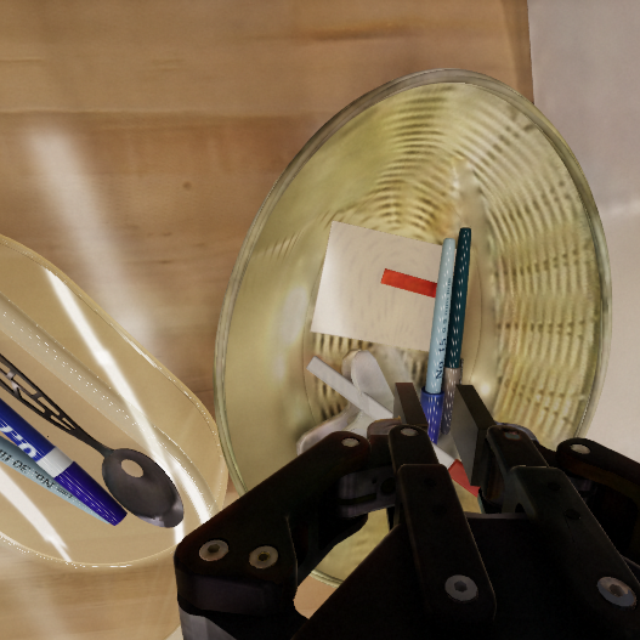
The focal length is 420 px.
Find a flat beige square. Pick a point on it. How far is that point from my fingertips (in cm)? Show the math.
Where the fingertips would meet: pixel (431, 407), depth ≈ 17.0 cm
Flat beige square: pixel (395, 282), depth ≈ 22.2 cm
Ahead = object depth − fingertip depth = 22.2 − 17.0 = 5.2 cm
Right of the fingertips ≈ -1.0 cm
Down from the fingertips ≈ -5.8 cm
Total distance = √(ahead² + right² + down²) = √(5.2² + (-1.0)² + (-5.8)²) = 7.9 cm
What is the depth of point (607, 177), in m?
0.23
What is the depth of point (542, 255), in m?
0.20
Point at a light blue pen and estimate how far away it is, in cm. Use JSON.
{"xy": [432, 402], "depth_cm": 23.8}
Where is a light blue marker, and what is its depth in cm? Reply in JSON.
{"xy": [1, 452], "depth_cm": 22.6}
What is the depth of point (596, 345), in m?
0.19
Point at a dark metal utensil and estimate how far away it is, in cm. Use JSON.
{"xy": [165, 503], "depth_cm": 25.5}
